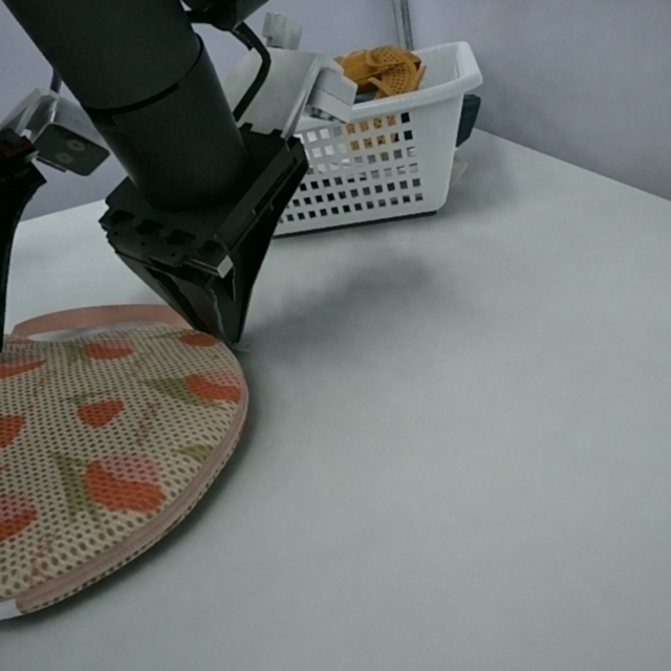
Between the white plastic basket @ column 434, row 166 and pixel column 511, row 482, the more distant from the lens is the white plastic basket @ column 434, row 166.
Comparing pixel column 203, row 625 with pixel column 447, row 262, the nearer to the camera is pixel column 203, row 625.
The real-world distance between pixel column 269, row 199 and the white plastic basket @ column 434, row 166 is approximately 187 millimetres.
